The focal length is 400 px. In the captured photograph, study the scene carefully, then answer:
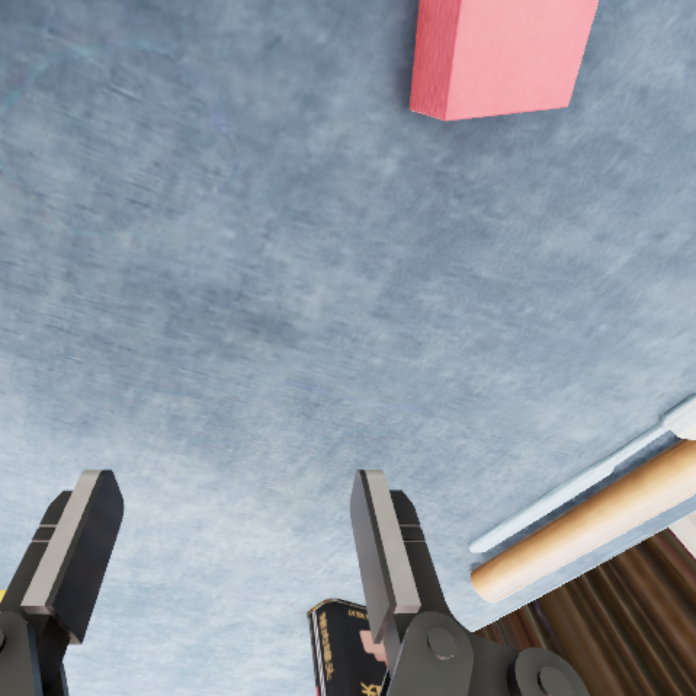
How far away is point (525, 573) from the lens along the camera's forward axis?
12.77 inches

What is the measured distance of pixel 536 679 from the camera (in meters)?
0.079

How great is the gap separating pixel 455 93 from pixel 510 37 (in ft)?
0.054

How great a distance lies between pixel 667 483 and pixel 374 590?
25.9 cm

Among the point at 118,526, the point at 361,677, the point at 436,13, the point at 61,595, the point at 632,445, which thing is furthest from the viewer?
the point at 361,677

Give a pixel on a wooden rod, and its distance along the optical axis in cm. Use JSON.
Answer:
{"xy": [523, 564], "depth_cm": 32.4}

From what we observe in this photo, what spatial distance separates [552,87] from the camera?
130 millimetres

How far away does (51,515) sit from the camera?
8.8 centimetres

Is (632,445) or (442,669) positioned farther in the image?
(632,445)

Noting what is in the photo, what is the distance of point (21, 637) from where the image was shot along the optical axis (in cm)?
6.3

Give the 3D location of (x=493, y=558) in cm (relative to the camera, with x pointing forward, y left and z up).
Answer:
(34.6, -10.5, -17.2)

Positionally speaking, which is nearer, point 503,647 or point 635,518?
point 503,647

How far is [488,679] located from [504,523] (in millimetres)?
260

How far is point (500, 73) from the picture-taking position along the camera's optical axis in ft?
0.409

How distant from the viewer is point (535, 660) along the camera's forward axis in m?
0.082

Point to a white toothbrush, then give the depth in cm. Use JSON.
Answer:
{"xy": [688, 422], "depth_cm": 26.5}

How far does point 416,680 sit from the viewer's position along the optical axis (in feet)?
0.243

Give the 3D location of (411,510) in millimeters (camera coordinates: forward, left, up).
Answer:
(109, -14, -44)

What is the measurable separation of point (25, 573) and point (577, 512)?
331 mm
